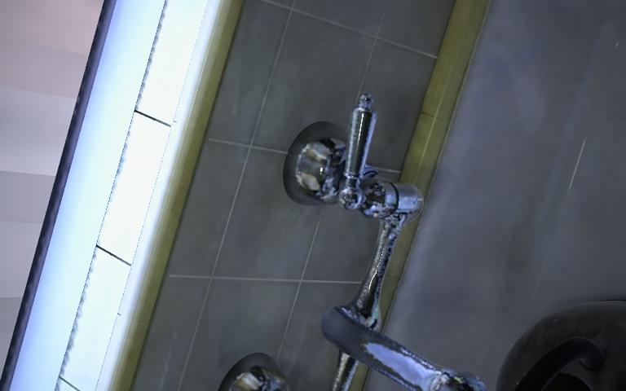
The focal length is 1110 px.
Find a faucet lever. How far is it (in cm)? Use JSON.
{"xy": [345, 197], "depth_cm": 81.0}
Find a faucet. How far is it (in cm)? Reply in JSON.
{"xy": [422, 373], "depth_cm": 74.8}
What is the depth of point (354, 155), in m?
0.810
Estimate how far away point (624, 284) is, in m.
1.062
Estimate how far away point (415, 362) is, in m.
0.758
